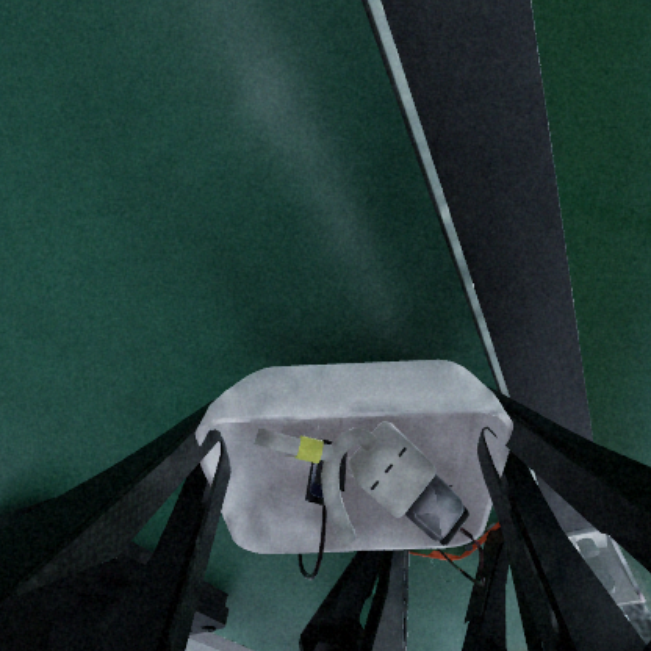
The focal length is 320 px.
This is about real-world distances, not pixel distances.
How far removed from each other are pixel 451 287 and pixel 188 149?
0.343ft

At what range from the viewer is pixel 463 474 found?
110 millimetres

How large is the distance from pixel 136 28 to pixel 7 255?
0.308ft

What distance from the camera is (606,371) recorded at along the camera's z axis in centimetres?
15.3

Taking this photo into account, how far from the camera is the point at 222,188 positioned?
0.341ft

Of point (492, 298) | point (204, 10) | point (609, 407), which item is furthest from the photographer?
point (609, 407)

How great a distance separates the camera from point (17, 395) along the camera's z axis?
0.17 m

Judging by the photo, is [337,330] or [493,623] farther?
[493,623]

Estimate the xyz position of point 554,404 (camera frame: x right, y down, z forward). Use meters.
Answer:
(0.124, 0.038, 0.162)

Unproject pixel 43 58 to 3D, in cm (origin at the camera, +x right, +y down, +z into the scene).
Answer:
(-7.6, -7.5, 8.6)

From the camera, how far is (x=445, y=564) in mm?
276

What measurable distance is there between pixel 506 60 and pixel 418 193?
0.140 feet

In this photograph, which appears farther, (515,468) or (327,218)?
(327,218)

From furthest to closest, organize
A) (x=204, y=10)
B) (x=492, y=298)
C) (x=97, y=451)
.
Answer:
1. (x=97, y=451)
2. (x=492, y=298)
3. (x=204, y=10)

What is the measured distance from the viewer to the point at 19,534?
53 mm

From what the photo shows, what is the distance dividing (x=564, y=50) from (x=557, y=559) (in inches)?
5.30

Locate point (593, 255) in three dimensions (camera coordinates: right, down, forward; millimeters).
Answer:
(110, -31, 116)

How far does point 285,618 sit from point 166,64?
1.476ft

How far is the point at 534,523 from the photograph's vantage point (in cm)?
7.8

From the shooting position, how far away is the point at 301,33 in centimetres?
7.8

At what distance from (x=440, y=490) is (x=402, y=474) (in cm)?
1.4

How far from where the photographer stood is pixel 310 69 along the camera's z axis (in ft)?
0.27

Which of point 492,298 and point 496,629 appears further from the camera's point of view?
point 496,629
